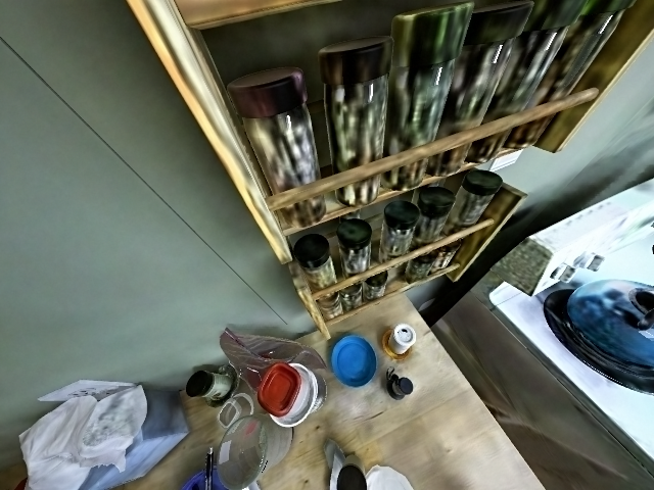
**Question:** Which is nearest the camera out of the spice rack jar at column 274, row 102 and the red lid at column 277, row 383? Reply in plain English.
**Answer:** the spice rack jar

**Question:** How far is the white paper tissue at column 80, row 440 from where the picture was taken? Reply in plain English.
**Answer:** Roughly 308 mm.

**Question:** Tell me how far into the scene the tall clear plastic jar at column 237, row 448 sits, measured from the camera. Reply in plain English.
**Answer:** Around 301 mm.

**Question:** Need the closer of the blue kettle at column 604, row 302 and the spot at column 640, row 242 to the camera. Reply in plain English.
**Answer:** The blue kettle at column 604, row 302 is closest.

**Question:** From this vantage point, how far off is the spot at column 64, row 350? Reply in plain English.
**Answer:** It's about 277 mm away.

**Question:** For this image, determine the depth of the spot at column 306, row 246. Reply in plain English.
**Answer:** The depth is 222 mm.

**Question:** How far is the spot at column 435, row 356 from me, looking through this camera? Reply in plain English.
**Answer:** That's 495 mm.

